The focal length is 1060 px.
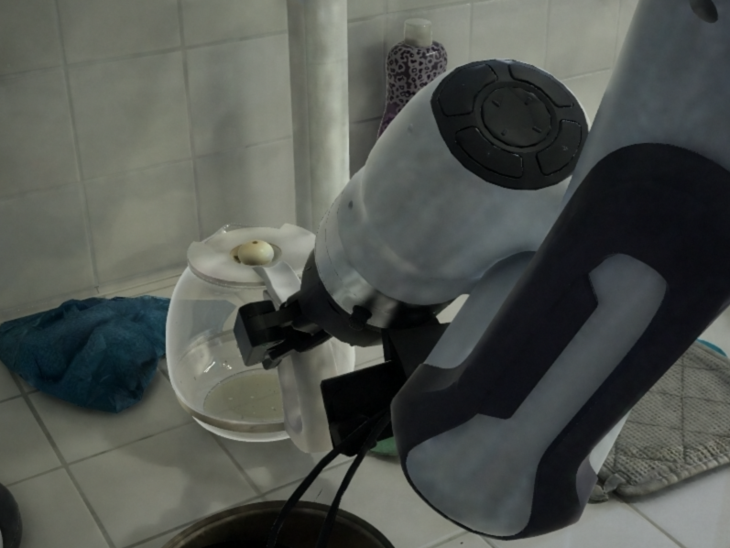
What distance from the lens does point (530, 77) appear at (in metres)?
0.47

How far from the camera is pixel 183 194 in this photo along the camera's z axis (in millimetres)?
1063

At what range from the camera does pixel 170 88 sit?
1010 millimetres

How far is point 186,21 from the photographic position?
0.99m

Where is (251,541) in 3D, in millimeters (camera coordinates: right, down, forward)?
(-71, 167, 664)

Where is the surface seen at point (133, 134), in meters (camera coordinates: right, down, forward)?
(-0.219, -0.132, 1.009)

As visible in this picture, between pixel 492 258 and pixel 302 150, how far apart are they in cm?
54.5

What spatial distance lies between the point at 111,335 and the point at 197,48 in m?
0.29

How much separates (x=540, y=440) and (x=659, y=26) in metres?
0.18

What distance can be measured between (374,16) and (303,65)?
151mm

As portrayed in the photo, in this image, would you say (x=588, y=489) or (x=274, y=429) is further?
(x=274, y=429)

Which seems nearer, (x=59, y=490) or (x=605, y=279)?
(x=605, y=279)

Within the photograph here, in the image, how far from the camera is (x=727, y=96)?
30.5 cm

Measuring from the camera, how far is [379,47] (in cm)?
111.3

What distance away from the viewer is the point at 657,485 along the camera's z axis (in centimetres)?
77.4

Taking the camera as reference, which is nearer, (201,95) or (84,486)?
(84,486)

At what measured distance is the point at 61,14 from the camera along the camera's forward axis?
928mm

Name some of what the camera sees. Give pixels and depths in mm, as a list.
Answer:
- blue towel (85, 352): 888 mm
- tall hollow tube (318, 25): 960 mm
